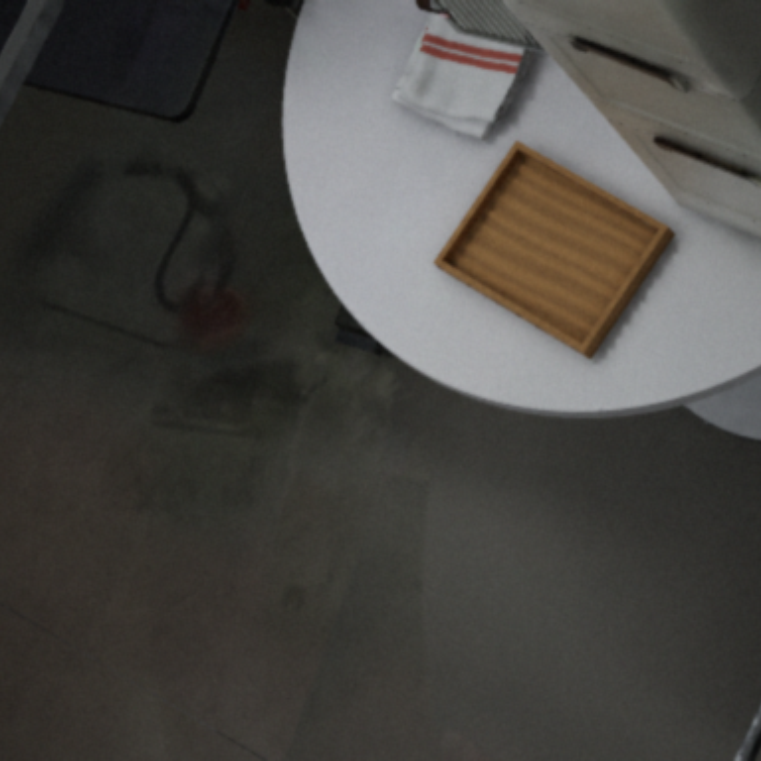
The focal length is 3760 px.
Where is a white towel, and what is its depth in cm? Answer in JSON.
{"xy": [484, 131], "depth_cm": 457.7}
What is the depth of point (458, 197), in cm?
458.3
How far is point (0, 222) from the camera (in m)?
5.746
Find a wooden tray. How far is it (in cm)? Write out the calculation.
Position in the image: (619, 296)
Opposite edges: (588, 346), (665, 231)
Size in the image = √((665 - 588)² + (346 - 231)²) = 138 px
True size ≈ 16.3 cm
Depth = focal length · true size / size in the image = 3760 · 16.3 / 138 = 444.1 cm
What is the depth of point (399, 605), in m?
5.272
